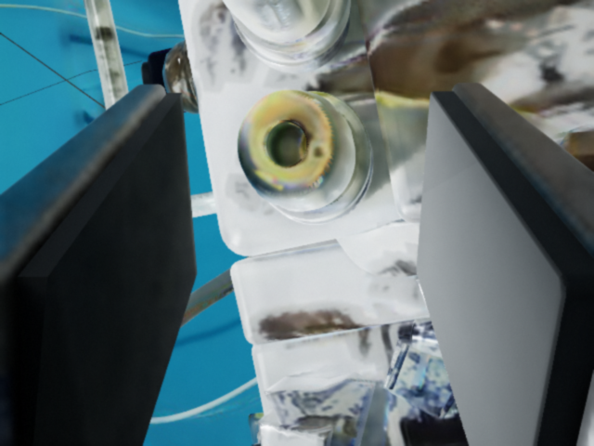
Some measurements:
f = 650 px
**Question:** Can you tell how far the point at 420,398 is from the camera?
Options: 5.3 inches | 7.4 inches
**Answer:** 5.3 inches

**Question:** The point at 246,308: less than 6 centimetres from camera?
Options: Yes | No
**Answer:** No

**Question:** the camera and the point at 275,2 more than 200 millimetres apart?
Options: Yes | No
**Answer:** No

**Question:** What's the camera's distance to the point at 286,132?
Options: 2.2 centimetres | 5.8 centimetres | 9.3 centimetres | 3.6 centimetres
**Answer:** 9.3 centimetres

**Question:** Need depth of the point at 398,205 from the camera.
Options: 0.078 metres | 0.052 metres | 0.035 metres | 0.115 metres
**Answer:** 0.115 metres

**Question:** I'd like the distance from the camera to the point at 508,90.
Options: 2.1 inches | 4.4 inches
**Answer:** 4.4 inches

